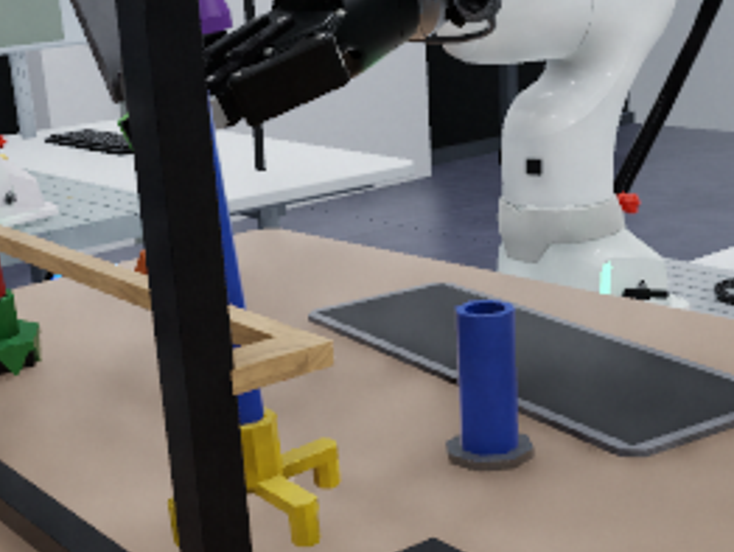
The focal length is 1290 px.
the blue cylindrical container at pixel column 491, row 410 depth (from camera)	68.5 centimeters.
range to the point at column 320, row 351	47.7 centimeters.
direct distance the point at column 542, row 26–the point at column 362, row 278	30.6 centimeters.
